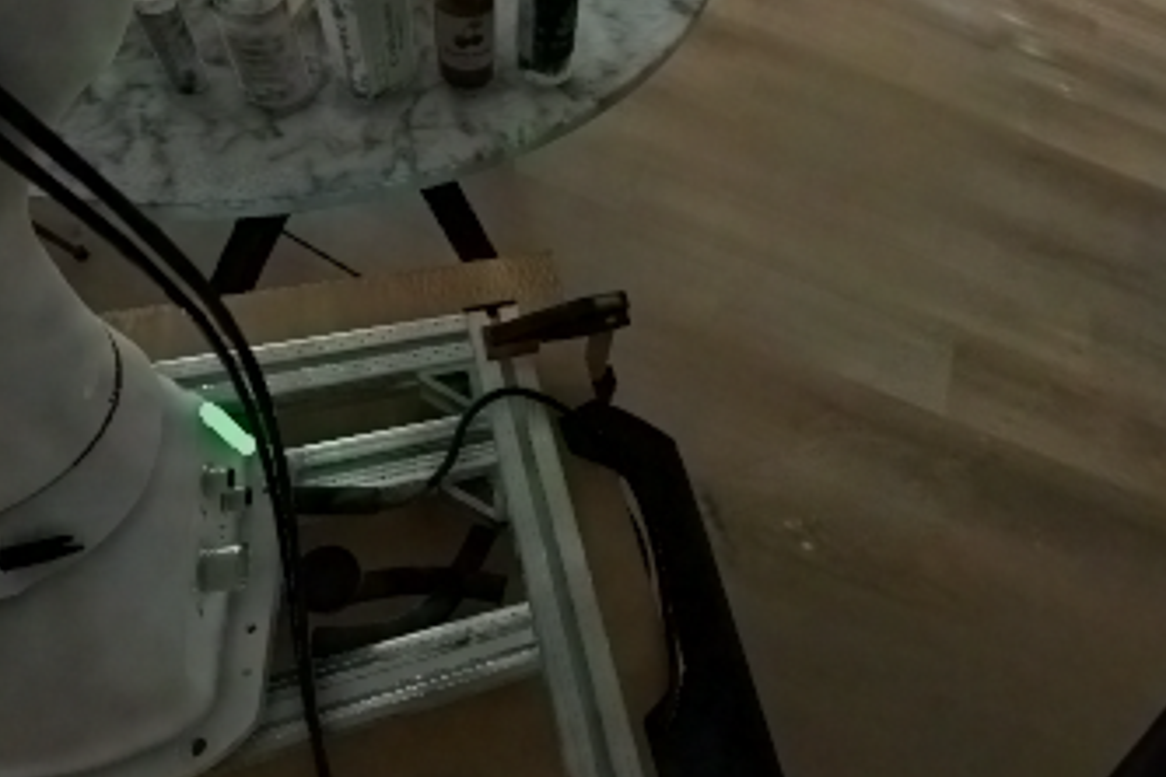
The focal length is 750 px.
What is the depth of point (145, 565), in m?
0.33
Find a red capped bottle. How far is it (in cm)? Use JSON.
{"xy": [463, 29], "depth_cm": 58.1}
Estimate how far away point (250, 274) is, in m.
1.11
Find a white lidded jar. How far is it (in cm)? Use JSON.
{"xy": [267, 75], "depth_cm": 56.3}
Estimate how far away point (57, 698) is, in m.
0.32
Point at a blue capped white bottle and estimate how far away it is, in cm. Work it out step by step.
Location: (362, 64)
Endpoints: (322, 30), (412, 20)
Span in pixels = sqrt((412 - 322)^2 + (30 - 20)^2) = 91 px
True span: about 6.6 cm
Distance = focal length * true span / span in pixels = 750 * 6.6 / 91 = 54.4 cm
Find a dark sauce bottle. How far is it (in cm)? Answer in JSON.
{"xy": [547, 15], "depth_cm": 59.1}
